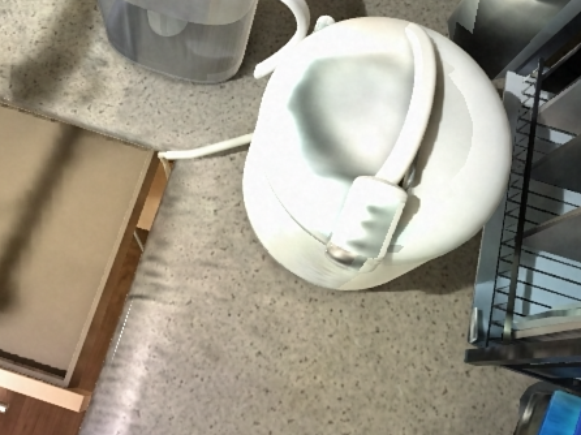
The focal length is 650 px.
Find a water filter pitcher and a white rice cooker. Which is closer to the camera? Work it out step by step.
Water filter pitcher: at (155, 21), depth ≈ 76.2 cm
White rice cooker: at (396, 98), depth ≈ 63.3 cm
Comparison: 63.3 < 76.2
Closer: white rice cooker
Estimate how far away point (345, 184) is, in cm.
60.1
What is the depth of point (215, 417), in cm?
74.6
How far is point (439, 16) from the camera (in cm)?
97.2
